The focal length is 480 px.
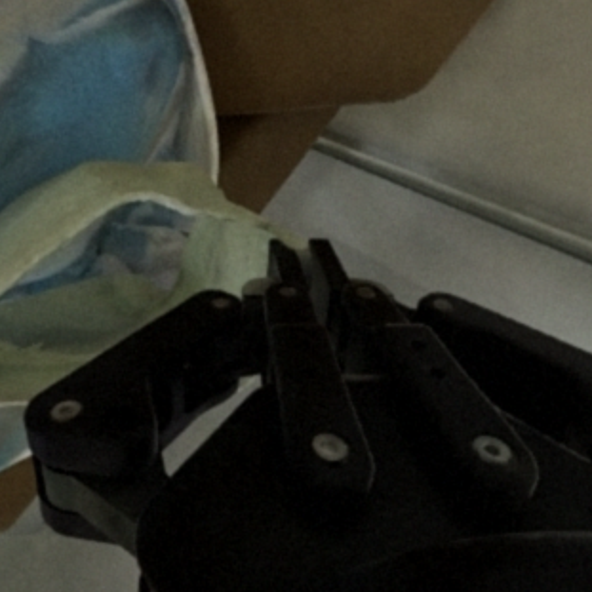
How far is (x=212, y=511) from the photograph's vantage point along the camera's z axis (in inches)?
2.79

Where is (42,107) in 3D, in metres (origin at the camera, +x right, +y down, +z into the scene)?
(-0.130, -0.095, 0.212)

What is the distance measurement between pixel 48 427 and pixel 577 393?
102 millimetres

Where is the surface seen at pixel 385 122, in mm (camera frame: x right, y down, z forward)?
(120, -277, 751)

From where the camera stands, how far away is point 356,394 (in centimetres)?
9.8

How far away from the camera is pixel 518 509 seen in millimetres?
78

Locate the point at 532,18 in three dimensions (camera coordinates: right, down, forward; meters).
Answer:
(0.193, -0.245, 0.432)

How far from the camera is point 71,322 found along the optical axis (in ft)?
0.880

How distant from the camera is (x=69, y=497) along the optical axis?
0.082 meters

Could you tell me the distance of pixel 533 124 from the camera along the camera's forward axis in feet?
1.835

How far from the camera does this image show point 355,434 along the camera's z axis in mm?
79

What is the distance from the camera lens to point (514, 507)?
0.255 feet

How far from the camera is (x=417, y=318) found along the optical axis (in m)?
0.131
